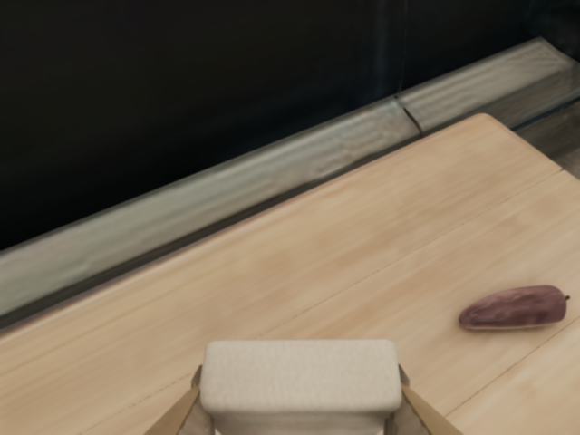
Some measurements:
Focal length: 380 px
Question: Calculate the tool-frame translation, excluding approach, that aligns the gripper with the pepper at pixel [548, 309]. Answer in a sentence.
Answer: Shift 9.9 inches to the right and 1.9 inches down.

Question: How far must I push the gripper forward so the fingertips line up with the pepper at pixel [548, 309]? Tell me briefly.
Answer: Approx. 8.6 inches.

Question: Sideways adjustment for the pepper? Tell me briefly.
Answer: Something like 9.9 inches to the right.

